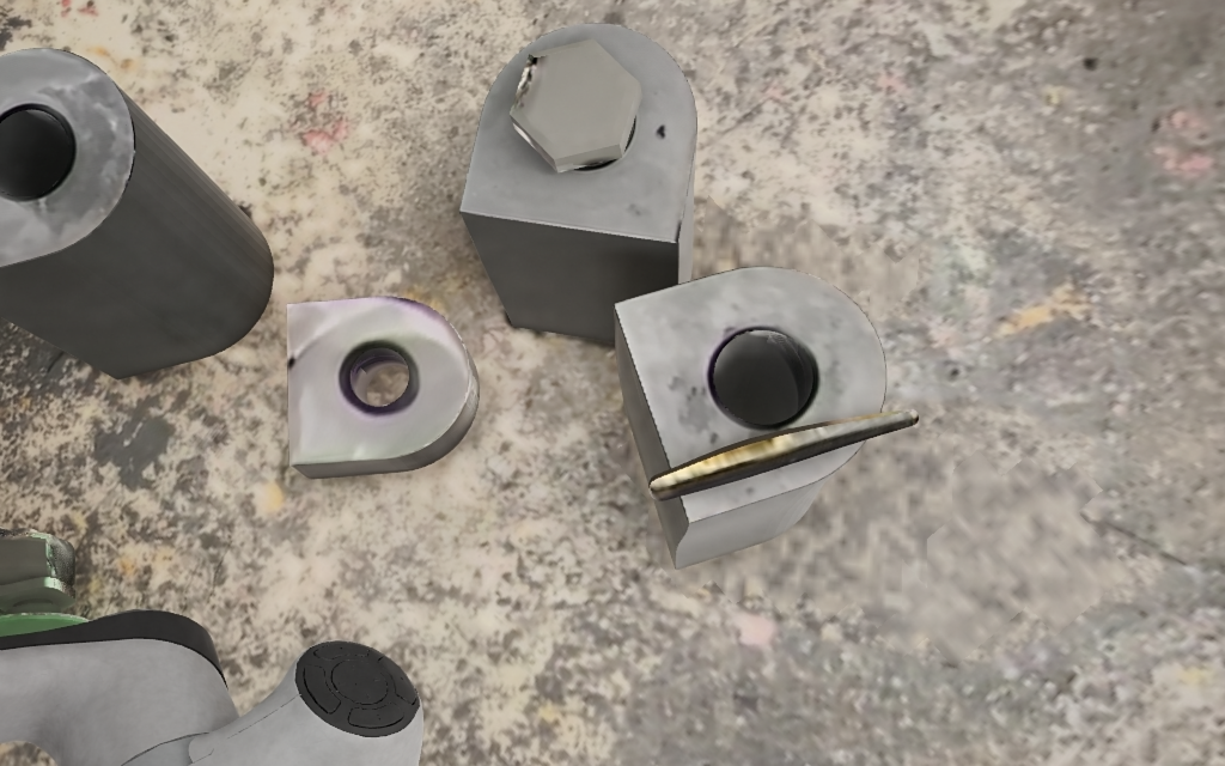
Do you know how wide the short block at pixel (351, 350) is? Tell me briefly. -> About 14.9cm across.
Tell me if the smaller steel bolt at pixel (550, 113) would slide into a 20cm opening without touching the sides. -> yes
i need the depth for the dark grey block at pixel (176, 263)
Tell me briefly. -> Close to 100.4cm.
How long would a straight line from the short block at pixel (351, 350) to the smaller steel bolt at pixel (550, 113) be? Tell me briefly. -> Close to 32.6cm.
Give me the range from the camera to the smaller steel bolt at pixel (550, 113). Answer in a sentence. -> It's 86.3cm away.
